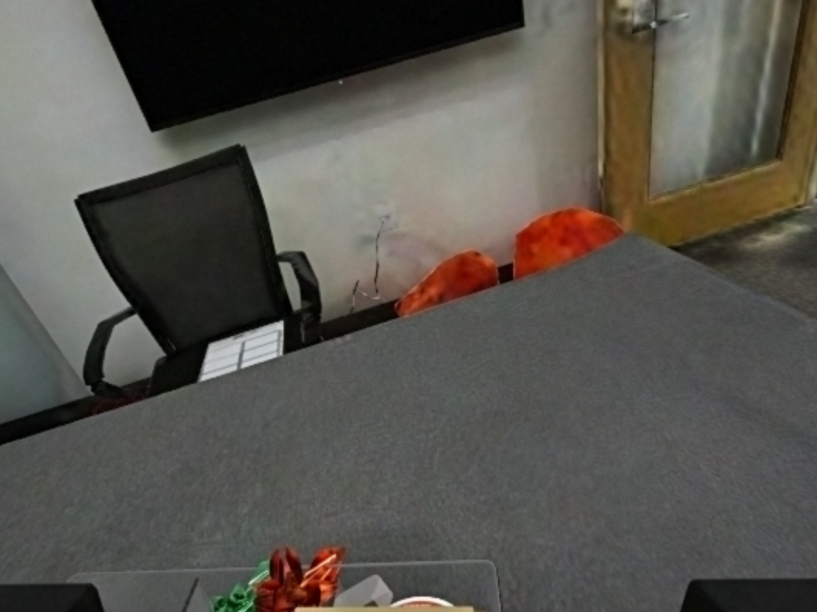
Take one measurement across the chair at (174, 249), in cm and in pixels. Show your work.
Actual size ≈ 49.6 cm
Endpoints: (151, 174), (206, 348)
Size in the image = sqrt((206 - 151)^2 + (348 - 174)^2) = 182 px
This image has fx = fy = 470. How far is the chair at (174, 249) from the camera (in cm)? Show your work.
Depth = focal length * actual size / size in the image = 470 * 49.6 / 182 = 128.1 cm
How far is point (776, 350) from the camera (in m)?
0.466
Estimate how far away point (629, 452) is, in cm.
41.0
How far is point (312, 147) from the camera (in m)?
1.709
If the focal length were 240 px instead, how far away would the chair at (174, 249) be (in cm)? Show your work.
Depth = focal length * actual size / size in the image = 240 * 49.6 / 182 = 65.4 cm
